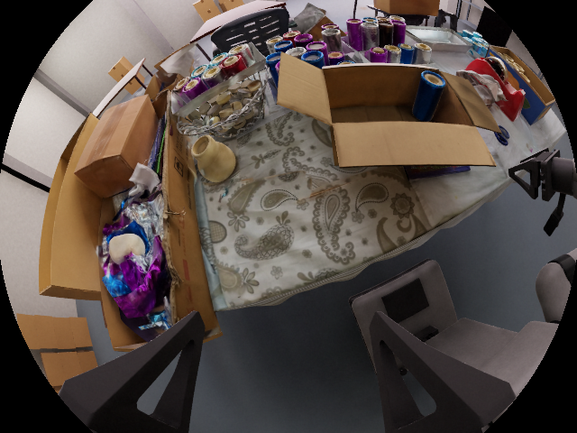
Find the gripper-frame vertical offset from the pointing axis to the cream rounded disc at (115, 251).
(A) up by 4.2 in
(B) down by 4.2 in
B
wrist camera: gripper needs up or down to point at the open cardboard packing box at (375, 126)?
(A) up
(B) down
A
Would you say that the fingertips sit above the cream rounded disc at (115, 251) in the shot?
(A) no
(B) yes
A
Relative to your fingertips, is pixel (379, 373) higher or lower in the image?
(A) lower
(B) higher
A
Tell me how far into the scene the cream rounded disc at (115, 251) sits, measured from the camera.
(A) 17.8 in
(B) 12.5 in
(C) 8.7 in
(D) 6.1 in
B
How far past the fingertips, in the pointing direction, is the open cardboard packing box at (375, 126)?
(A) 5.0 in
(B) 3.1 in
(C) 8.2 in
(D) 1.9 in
C
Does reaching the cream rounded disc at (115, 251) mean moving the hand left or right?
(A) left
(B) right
A
